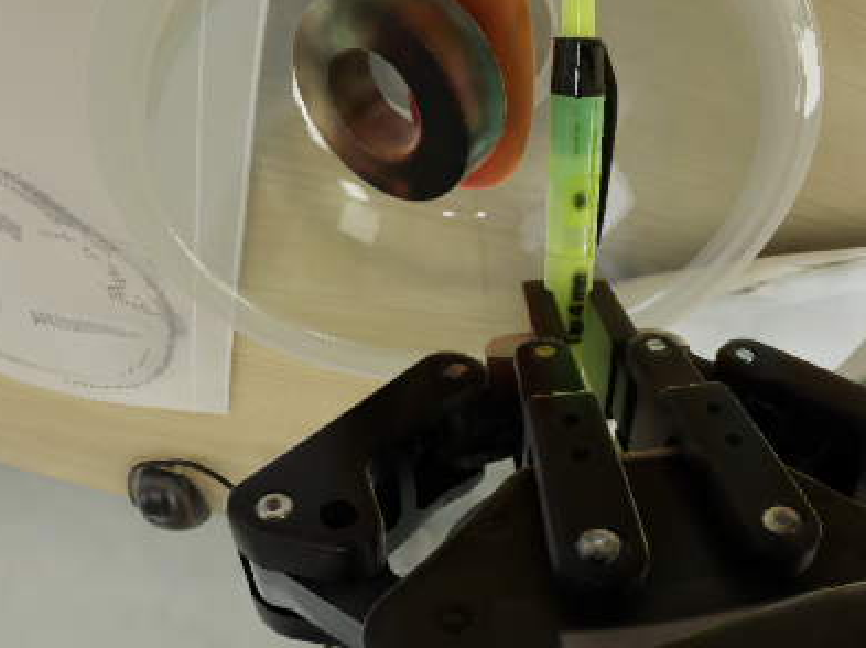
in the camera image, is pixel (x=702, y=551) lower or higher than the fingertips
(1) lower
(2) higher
1
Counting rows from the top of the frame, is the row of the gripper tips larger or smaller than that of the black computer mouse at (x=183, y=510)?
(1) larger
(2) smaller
2
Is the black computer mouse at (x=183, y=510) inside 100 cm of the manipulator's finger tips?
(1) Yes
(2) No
1
